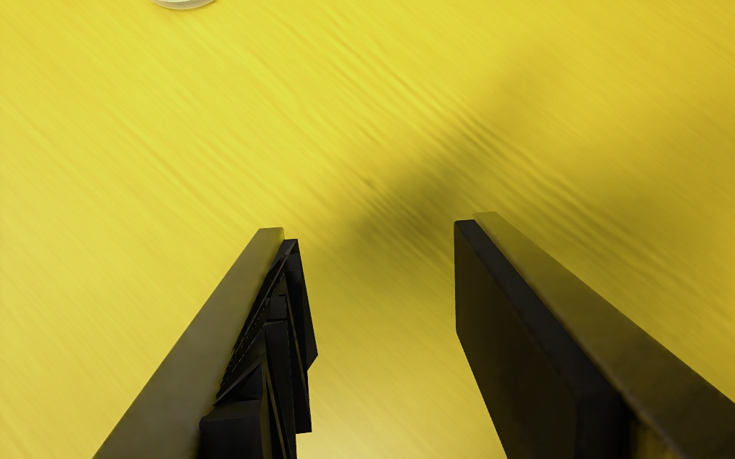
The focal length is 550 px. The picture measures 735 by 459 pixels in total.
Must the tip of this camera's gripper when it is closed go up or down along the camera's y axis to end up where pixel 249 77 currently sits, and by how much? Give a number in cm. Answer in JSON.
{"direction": "up", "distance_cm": 8.6}

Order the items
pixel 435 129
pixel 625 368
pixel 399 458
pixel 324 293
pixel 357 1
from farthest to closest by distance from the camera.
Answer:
pixel 357 1 → pixel 435 129 → pixel 324 293 → pixel 399 458 → pixel 625 368

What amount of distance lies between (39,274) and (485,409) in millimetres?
209

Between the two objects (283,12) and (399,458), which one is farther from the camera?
(283,12)

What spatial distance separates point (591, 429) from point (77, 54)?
31.5 cm

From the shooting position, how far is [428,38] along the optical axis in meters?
0.288

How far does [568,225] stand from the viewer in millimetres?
259

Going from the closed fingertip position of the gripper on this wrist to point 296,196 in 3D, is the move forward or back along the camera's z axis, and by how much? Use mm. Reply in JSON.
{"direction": "forward", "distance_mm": 176}

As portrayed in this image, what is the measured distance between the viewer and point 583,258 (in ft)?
0.833

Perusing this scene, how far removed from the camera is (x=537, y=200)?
26.2 centimetres

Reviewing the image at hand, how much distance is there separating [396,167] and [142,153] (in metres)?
0.124

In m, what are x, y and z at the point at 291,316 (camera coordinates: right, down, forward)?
(-0.009, 0.010, 0.065)

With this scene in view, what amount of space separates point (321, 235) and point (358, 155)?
0.146ft

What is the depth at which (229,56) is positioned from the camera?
284 mm

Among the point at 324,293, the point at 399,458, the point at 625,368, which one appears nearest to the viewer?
the point at 625,368

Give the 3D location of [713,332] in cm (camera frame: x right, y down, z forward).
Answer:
(15.4, 4.6, 24.4)

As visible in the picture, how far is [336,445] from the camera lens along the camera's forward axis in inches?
9.04

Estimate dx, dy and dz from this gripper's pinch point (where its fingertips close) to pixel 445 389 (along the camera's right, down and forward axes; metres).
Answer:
(0.031, 0.061, 0.151)

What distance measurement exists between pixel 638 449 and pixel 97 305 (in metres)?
0.253

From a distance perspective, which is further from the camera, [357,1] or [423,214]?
[357,1]

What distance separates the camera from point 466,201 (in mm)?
262

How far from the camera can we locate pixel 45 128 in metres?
0.272

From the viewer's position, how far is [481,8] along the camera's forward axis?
29.4 centimetres

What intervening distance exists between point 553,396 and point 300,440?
20.6cm

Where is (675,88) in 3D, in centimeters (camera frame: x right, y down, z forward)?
(15.7, -7.2, 28.0)

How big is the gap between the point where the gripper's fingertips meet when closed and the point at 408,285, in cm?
16.6

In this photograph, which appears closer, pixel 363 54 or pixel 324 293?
pixel 324 293
